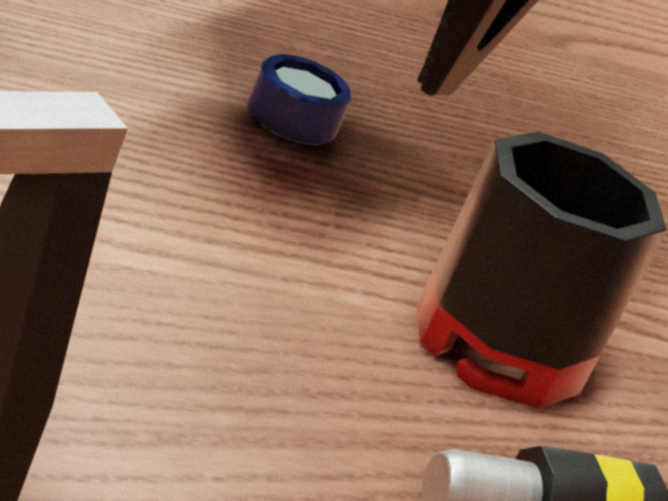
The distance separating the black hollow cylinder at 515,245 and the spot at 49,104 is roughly 14.9 centimeters.
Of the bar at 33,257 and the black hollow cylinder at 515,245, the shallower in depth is the bar.
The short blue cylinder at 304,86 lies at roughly 50.3 centimeters from the camera.
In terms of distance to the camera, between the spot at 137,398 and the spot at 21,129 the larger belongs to the spot at 137,398.
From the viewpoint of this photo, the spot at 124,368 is 39.3 centimeters away.
